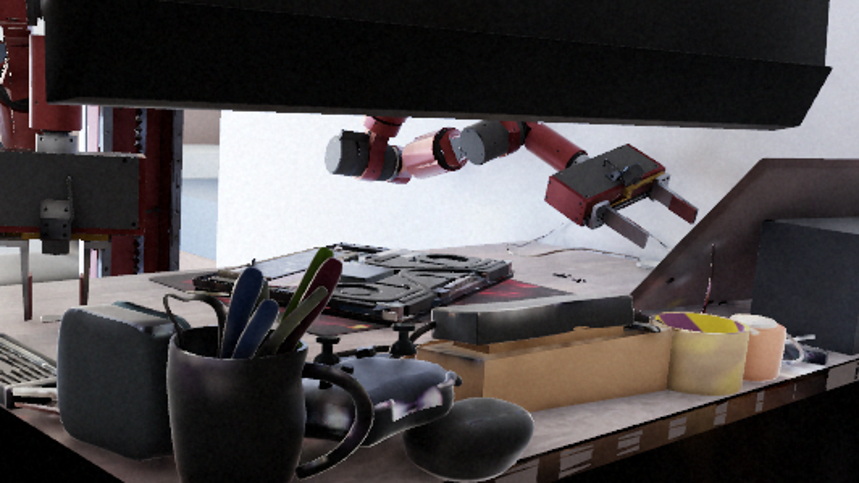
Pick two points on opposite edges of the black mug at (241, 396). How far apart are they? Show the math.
Physical span ≈ 11.3 cm
Opposite edges: (168, 399), (366, 391)
Span in pixels = √((366 - 168)² + (399 - 391)²) = 198 px
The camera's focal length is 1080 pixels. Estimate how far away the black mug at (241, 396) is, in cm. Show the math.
Depth = focal length × physical span / span in pixels = 1080 × 11.3 / 198 = 61.6 cm
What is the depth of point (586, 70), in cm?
89.2
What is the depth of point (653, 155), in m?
1.58
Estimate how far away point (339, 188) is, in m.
2.08
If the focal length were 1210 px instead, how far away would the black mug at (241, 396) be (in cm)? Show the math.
Depth = focal length × physical span / span in pixels = 1210 × 11.3 / 198 = 69.1 cm
